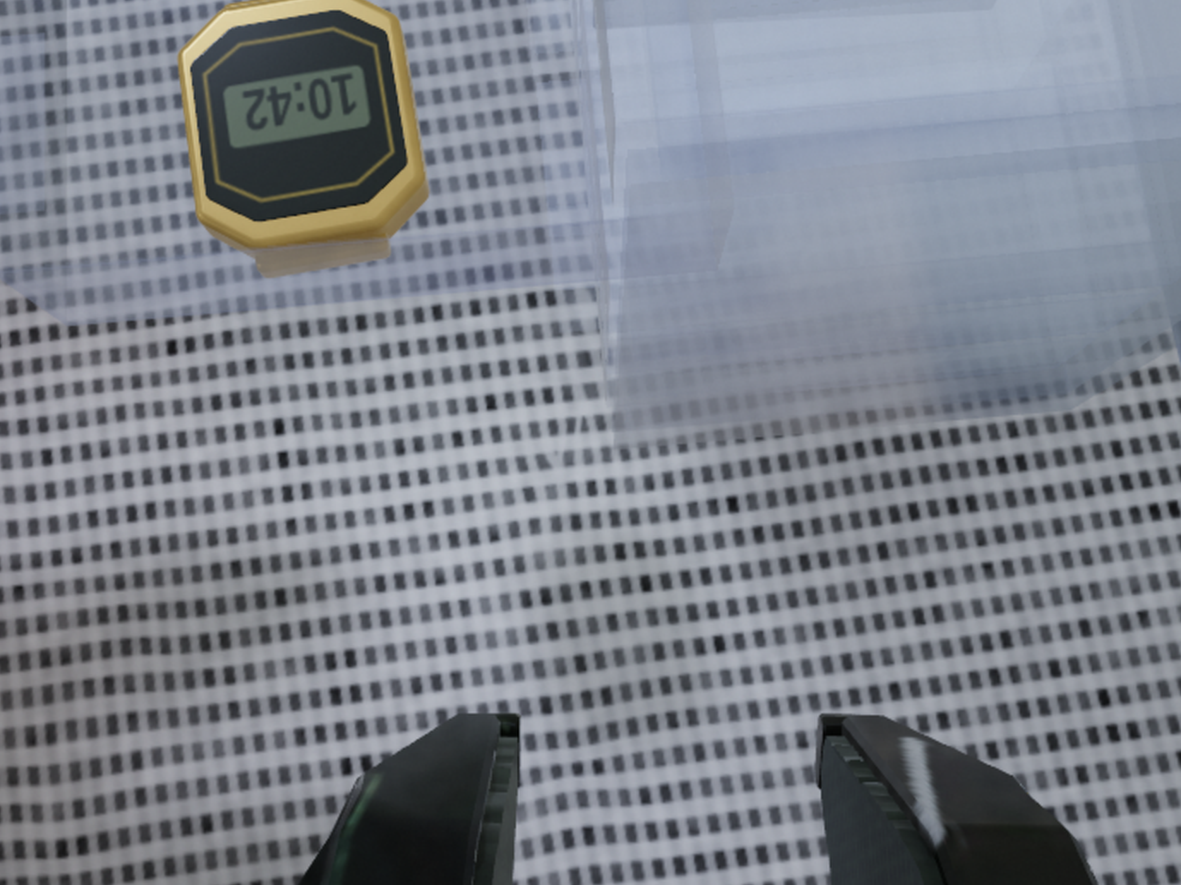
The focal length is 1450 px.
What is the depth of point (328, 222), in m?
0.19
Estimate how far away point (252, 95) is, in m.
0.20
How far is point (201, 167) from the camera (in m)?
0.20
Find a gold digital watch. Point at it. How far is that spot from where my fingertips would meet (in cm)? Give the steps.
Where the fingertips would meet: at (675, 754), depth ~ 10.7 cm
Gold digital watch: at (335, 146), depth ~ 19.5 cm
Forward = object depth - fingertip depth = 19.5 - 10.7 = 8.8 cm
Right of the fingertips ~ -4.0 cm
Down from the fingertips ~ -5.7 cm
Total distance = sqrt(forward**2 + right**2 + down**2) = sqrt(8.8**2 + (-4.0)**2 + (-5.7)**2) = 11.2 cm
